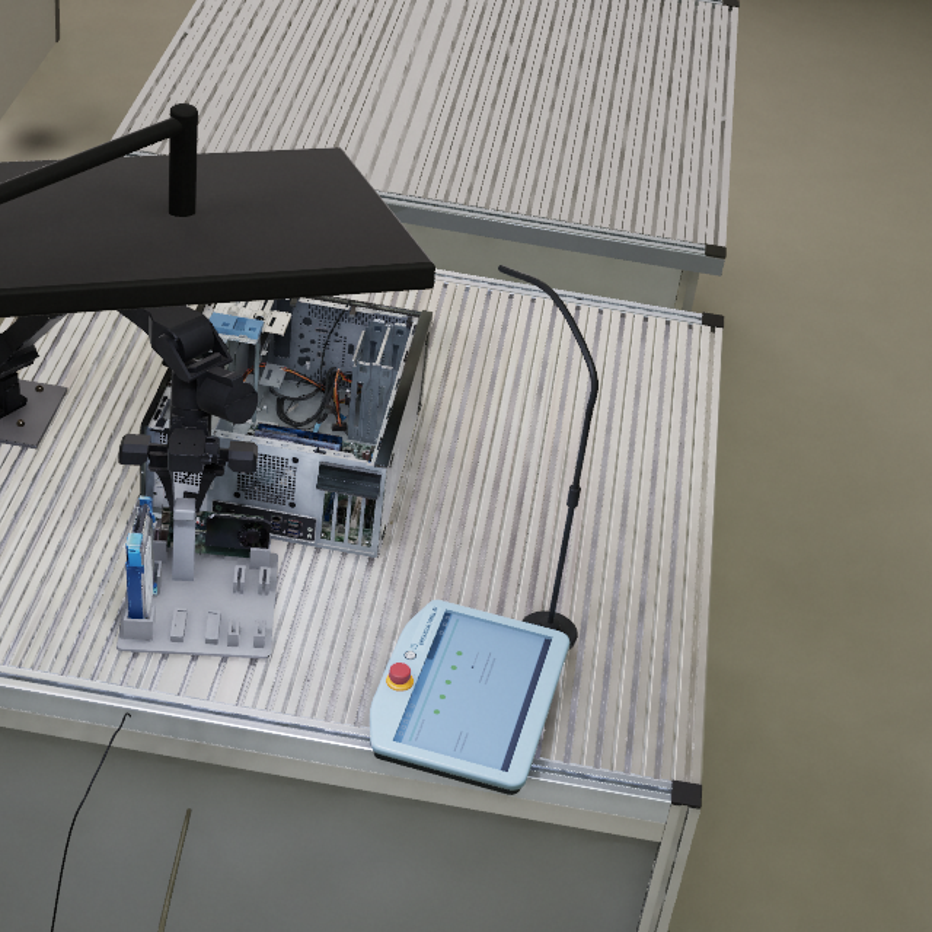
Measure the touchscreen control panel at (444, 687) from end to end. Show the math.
Real span ≈ 22.6 cm
Edge pixels: (384, 671), (547, 716)
Apparent span = √((547 - 384)² + (716 - 671)²) = 169 px
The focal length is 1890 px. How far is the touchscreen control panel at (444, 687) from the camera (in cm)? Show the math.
Depth = focal length · real span / apparent span = 1890 · 22.6 / 169 = 252.7 cm
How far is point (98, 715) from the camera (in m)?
2.515
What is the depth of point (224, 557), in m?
2.745
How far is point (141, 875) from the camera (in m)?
2.733
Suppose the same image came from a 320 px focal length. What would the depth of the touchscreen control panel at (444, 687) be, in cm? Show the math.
Depth = focal length · real span / apparent span = 320 · 22.6 / 169 = 42.8 cm
